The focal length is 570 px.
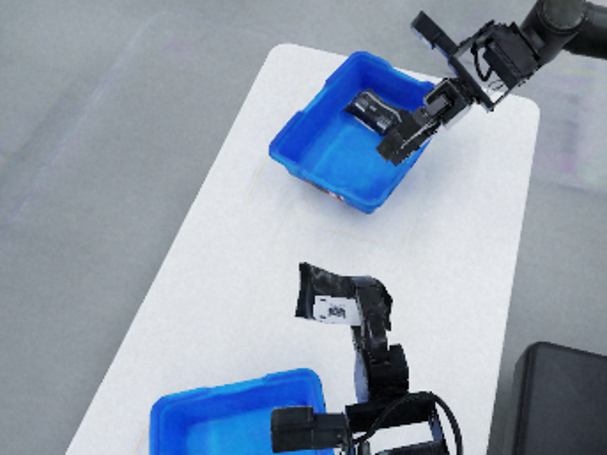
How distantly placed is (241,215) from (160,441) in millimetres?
423

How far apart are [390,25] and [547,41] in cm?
174.2

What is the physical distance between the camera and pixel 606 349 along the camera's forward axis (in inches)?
63.35

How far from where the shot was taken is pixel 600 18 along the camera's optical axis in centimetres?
77.1

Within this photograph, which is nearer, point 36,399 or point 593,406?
point 593,406

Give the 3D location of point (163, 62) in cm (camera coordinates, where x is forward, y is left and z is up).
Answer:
(238.9, 51.8, 63.6)

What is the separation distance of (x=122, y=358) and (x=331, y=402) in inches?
13.31

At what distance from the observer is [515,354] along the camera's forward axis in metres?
1.63

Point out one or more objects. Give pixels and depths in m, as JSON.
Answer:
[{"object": "black packet", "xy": [324, 300], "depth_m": 0.714}]

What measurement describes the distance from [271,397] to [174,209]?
4.117 feet

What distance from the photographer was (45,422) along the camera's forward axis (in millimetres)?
1677

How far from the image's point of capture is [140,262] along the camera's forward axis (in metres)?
1.92

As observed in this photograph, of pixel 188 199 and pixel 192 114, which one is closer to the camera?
pixel 188 199

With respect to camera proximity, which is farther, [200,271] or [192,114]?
[192,114]

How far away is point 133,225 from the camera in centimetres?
199.6

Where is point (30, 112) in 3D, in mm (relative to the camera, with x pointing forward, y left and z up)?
(2291, 951, 407)

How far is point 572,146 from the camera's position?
6.668 feet

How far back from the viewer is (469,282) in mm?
962
